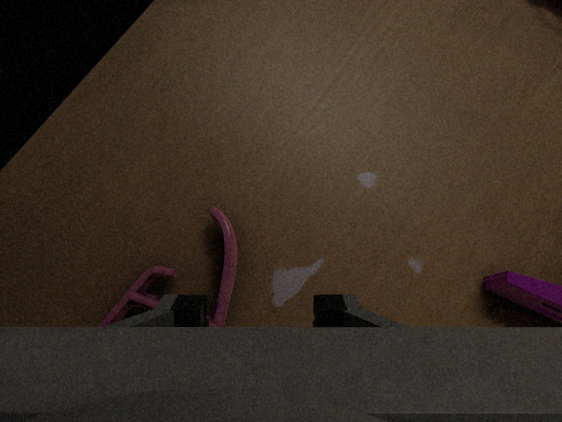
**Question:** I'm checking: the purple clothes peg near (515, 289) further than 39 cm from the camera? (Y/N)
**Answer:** N

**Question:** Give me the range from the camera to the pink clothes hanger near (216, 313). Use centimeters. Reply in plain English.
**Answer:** About 25.8 cm.

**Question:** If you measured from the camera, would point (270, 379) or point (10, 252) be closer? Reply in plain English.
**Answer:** Point (270, 379) is nearer.

